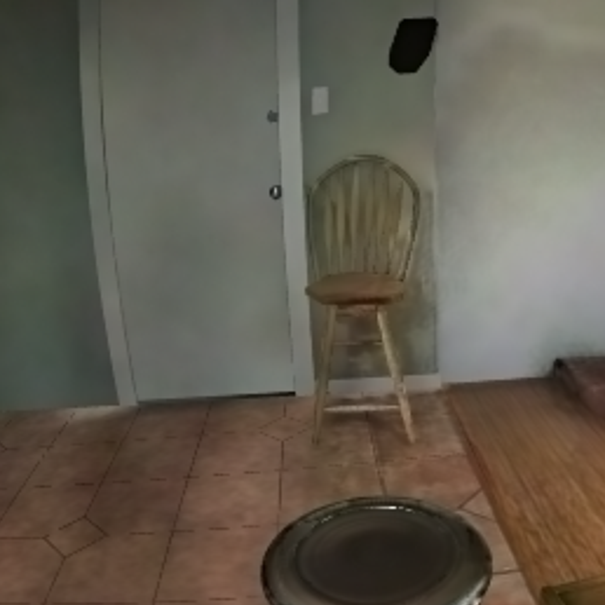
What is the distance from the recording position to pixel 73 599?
1763 millimetres

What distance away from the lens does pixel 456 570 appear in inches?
6.11

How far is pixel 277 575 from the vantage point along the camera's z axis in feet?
0.534

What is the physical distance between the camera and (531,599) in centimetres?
155.8

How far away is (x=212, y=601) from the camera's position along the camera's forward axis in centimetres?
171.7

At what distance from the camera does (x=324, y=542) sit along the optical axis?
17.5 centimetres

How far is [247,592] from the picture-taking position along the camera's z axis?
1.745 meters
